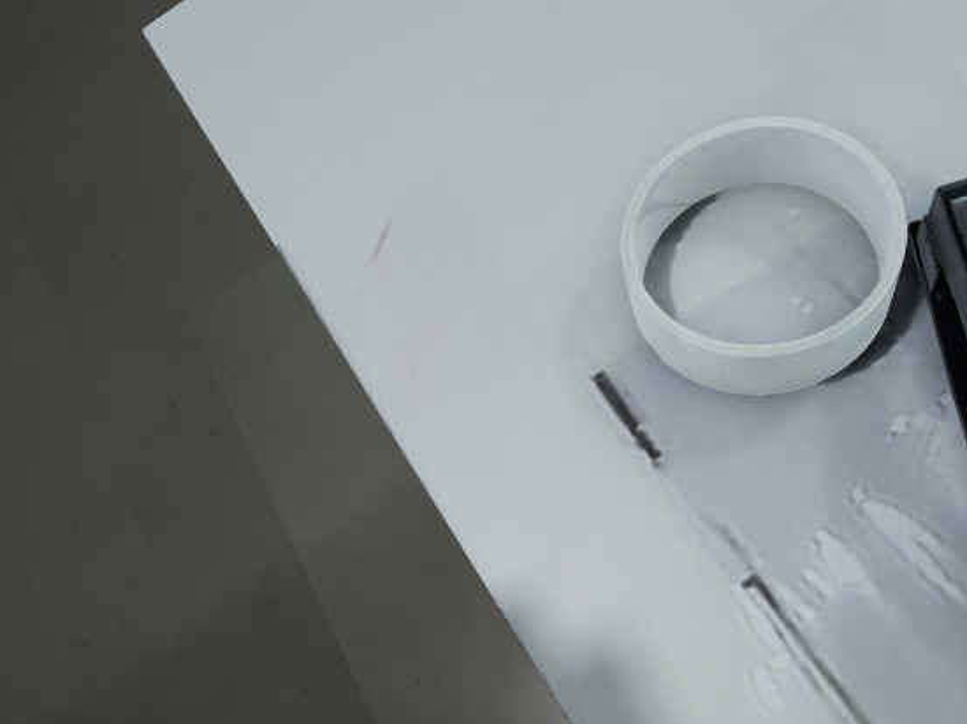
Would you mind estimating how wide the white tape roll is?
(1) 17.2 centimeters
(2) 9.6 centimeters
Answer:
2
